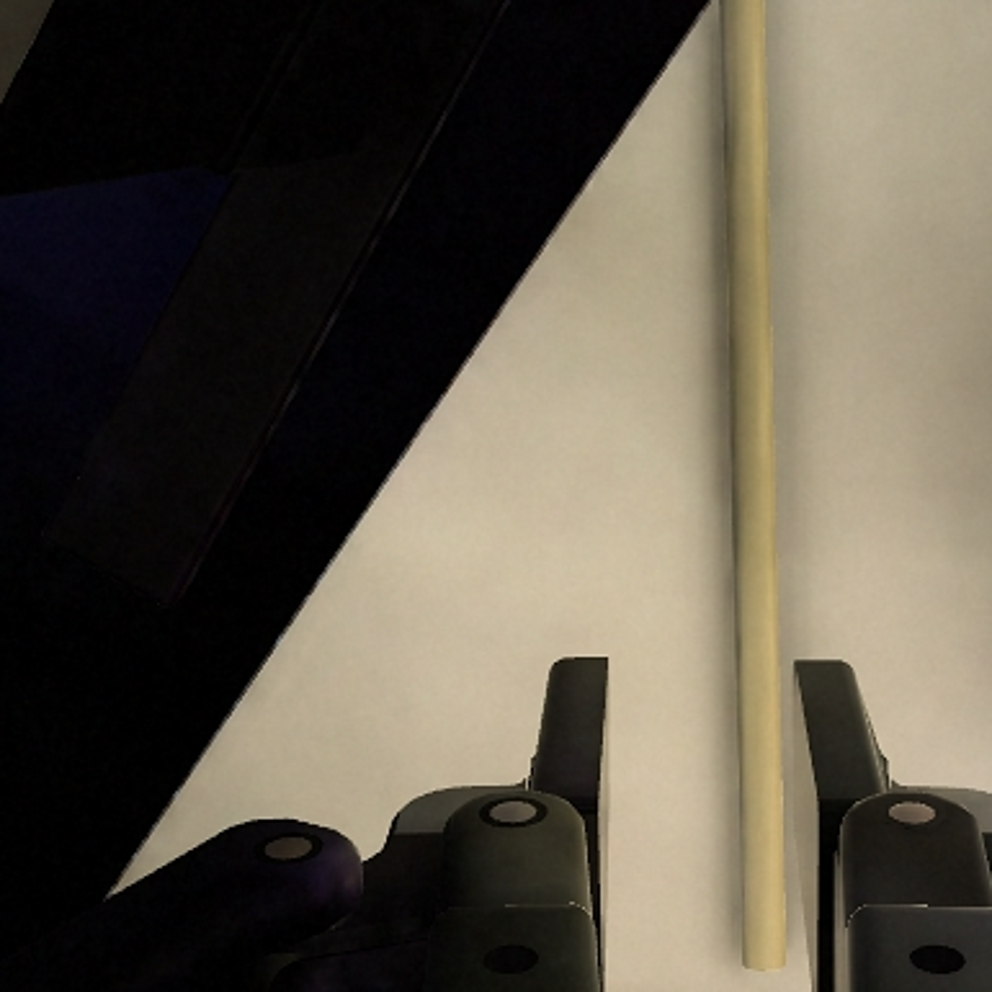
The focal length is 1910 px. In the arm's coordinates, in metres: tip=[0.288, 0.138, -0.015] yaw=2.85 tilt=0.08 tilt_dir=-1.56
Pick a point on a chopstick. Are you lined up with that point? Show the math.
Chopstick: pixel (743, 354)
Going straight down, the gripper lands at: (707, 614)
Error right in the image ~ 0.004 m
Error up in the image ~ 0.038 m
Image right, in the arm's axes = (cos(yaw), sin(yaw)) = (cos(2.85), sin(2.85)) = (-0.958, 0.287)
Image up, in the arm's axes = (-sin(yaw), cos(yaw)) = (-0.287, -0.958)
Move = error right * image right + error up * image up = 0.004 * (-0.958, 0.287) + 0.038 * (-0.287, -0.958) = (-0.015, -0.035) m
Goal = tip + move = (0.288, 0.138) + (-0.015, -0.035) = (0.273, 0.103) m
Length of the move = sqrt((-0.015)**2 + (-0.035)**2) = 0.038 m
Lined up (within 0.02 m)? 0.038 >= 0.02, so no
